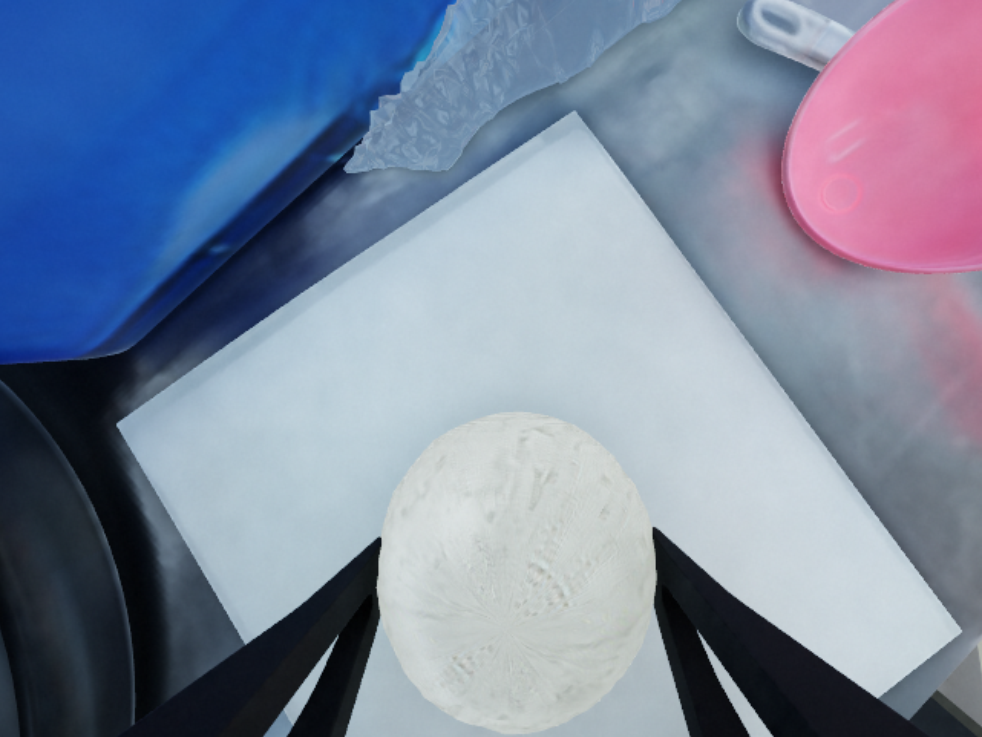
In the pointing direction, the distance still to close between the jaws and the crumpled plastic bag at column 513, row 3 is 7 cm.
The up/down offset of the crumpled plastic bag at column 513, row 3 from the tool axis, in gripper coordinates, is 18 cm up.
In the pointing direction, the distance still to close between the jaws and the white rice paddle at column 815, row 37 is 9 cm.
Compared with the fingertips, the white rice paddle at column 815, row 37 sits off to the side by 13 cm right.
